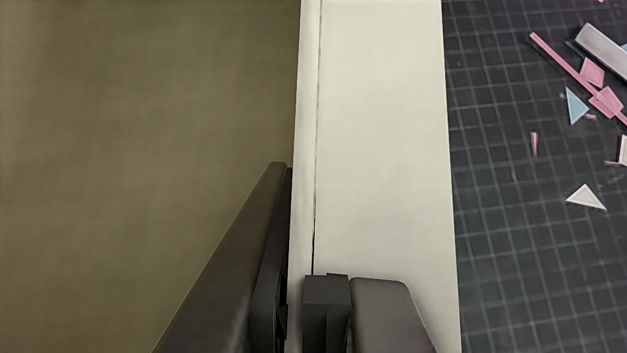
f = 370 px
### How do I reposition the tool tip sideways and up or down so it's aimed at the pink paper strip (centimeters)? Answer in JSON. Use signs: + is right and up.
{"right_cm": 11.4, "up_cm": 3.1}

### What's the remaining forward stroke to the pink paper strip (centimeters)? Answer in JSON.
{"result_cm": 14.0}

